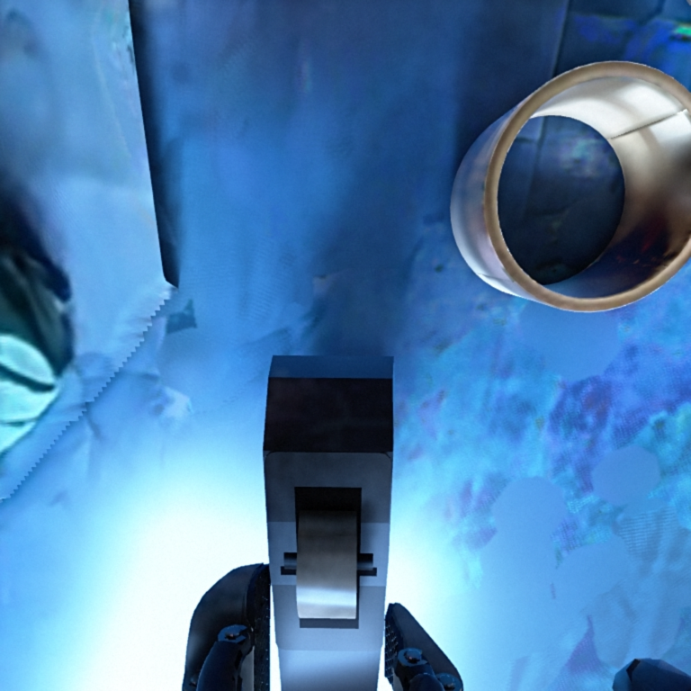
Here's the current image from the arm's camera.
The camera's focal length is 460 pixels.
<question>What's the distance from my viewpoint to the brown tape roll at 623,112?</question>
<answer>It's about 7.0 in away.</answer>
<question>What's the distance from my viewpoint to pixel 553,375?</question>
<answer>It's about 9.0 in away.</answer>
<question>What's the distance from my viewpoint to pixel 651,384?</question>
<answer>It's about 9.1 in away.</answer>
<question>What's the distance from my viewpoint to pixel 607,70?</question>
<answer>It's about 6.0 in away.</answer>
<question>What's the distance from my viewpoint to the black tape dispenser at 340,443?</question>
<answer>It's about 5.8 in away.</answer>
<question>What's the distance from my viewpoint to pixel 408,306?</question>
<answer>It's about 8.7 in away.</answer>
